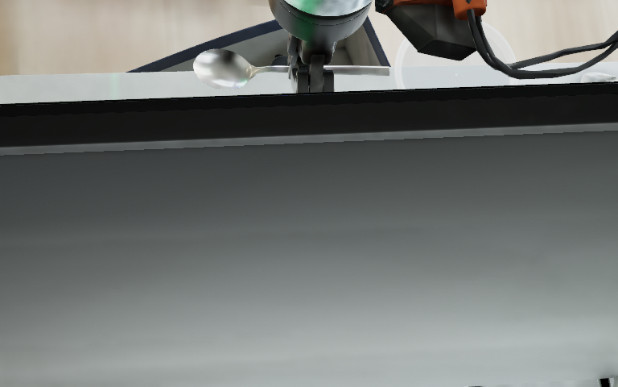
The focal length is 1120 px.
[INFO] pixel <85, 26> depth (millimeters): 1718
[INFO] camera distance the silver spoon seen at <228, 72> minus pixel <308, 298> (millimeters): 388
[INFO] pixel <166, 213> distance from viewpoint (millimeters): 425
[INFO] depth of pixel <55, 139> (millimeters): 376
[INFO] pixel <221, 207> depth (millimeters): 425
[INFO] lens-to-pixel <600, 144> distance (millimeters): 410
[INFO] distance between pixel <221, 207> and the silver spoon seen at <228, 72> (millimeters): 509
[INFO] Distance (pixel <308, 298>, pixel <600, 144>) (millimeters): 177
